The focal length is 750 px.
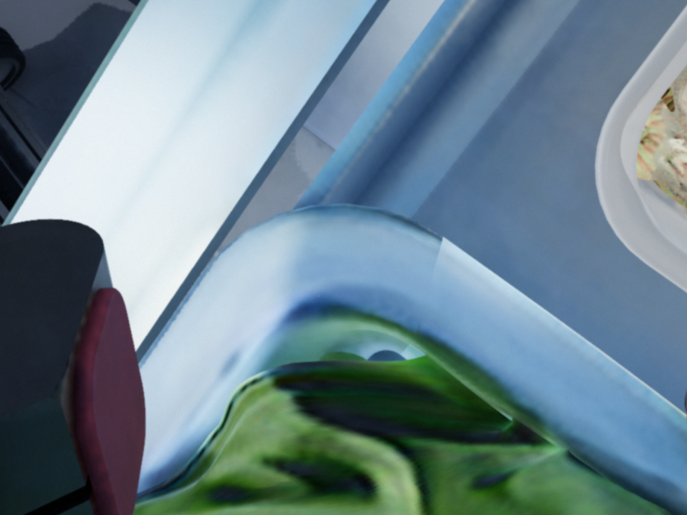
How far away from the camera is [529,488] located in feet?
0.631

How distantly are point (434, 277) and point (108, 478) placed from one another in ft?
0.357

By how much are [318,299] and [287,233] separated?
0.064 feet

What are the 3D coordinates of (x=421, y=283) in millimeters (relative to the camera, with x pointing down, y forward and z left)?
(7, 198, -21)

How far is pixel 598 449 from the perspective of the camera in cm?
19.8

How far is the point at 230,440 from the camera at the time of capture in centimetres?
20.4

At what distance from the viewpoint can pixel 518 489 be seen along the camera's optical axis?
19.2 centimetres

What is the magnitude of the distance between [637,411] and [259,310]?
4.06 inches

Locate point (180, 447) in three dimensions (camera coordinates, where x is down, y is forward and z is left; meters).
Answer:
(0.055, 0.219, 0.047)

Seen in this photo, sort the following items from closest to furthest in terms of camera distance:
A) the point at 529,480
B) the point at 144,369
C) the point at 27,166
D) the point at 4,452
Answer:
the point at 4,452 → the point at 529,480 → the point at 144,369 → the point at 27,166

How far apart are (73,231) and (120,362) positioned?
0.083 feet

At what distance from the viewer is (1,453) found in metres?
0.095

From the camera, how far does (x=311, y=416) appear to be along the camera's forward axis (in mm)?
206

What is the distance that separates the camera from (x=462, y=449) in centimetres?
21.9

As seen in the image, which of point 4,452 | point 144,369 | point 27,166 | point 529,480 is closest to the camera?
point 4,452

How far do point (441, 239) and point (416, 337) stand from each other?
0.094 ft

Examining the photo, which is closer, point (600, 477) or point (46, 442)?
point (46, 442)

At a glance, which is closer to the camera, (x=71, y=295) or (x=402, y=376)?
(x=71, y=295)

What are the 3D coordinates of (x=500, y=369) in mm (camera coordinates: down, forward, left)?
(30, 199, -42)

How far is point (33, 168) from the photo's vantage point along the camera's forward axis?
755 millimetres

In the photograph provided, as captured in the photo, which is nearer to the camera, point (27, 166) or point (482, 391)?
point (482, 391)

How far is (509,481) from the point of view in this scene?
19.4 centimetres

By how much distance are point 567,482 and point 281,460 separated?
0.248 feet
